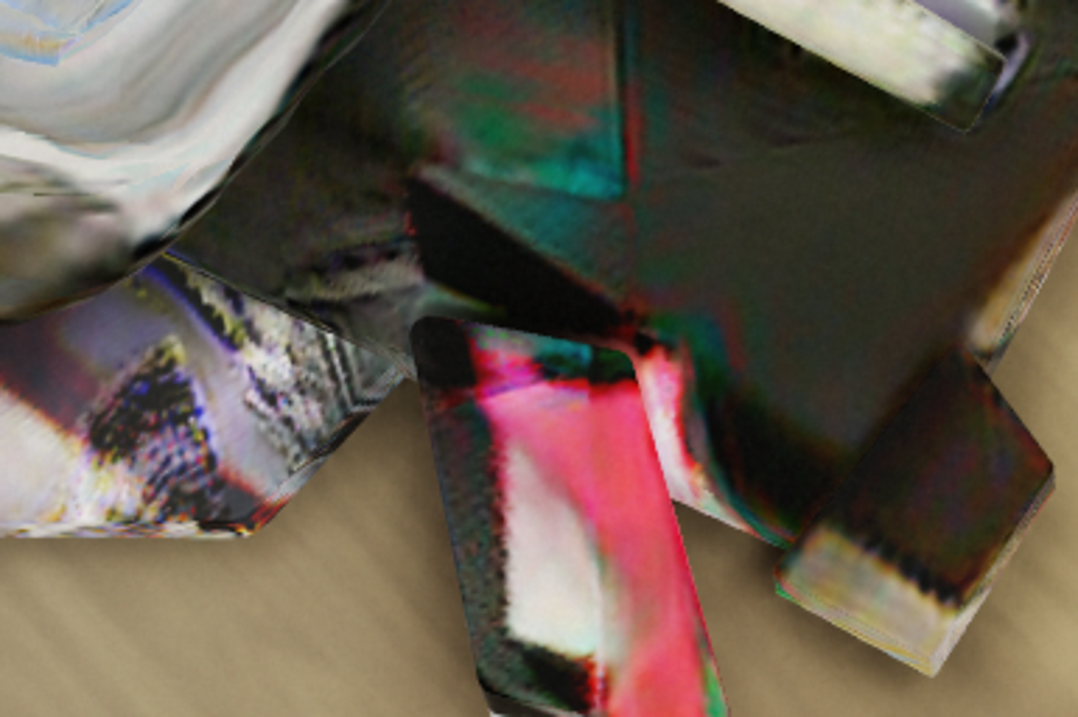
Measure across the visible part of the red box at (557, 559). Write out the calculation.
Real size ≈ 3.4 cm
Opposite edges: (459, 587), (677, 527)
Size in pixels = √((677 − 459)² + (587 − 527)²) = 226 px
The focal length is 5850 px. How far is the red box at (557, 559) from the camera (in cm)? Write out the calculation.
Depth = focal length × real size / size in pixels = 5850 × 3.4 / 226 = 88.0 cm
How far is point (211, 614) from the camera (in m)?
0.904
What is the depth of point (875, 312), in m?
0.897
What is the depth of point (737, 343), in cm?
89.6
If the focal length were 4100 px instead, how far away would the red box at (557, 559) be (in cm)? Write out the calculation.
Depth = focal length × real size / size in pixels = 4100 × 3.4 / 226 = 61.7 cm
